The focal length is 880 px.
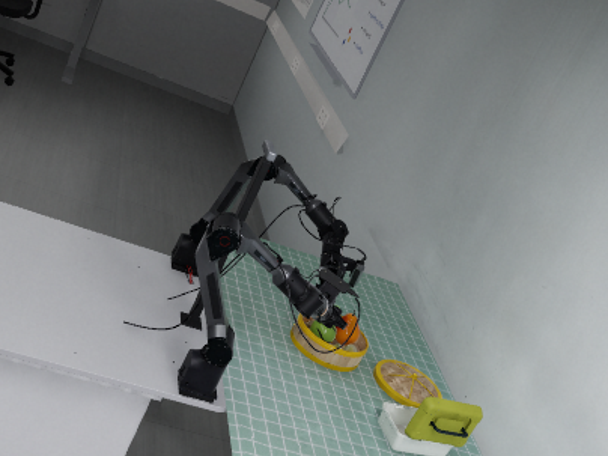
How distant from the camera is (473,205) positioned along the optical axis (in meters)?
2.916

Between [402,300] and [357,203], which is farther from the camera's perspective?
[357,203]

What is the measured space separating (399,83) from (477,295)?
4.697ft

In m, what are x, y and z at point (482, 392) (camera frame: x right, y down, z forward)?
(0.511, 0.470, 2.521)

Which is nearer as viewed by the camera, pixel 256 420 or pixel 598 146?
pixel 256 420

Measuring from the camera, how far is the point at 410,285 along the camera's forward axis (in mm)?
3148

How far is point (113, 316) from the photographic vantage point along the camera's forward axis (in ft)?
7.230

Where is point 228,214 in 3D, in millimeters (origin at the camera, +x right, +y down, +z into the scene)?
(-168, -30, 1942)

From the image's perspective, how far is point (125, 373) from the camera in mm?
2015

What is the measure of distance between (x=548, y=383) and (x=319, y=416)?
59.7cm

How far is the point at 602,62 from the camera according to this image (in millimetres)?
2501

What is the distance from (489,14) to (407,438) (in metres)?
1.754

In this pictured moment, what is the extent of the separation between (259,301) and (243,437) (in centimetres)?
67.1

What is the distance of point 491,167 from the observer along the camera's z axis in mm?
2887

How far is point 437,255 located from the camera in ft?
9.957

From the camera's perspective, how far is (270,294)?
2.686 metres

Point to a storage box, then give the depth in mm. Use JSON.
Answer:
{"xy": [455, 425], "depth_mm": 2179}

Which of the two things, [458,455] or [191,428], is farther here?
[191,428]
